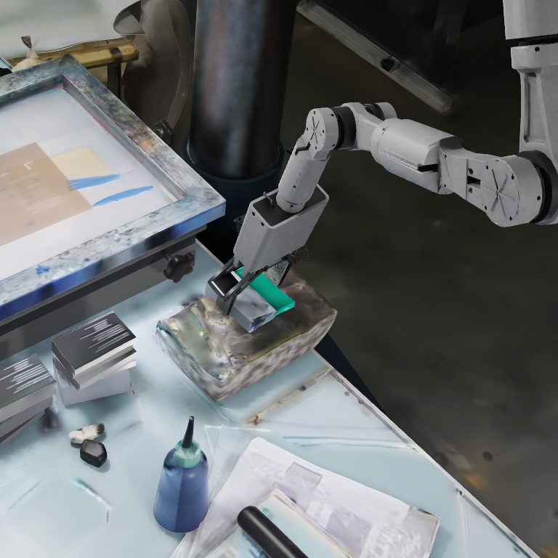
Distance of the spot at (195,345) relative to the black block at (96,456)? It's about 0.2 m.
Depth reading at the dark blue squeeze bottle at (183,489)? Somewhere near 1.3 m.
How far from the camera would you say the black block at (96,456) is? Its depth is about 1.4 m.
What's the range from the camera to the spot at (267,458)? About 1.4 m.
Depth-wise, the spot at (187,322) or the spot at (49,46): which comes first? The nearer one is the spot at (187,322).
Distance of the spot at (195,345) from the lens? I'd say 1.5 m.
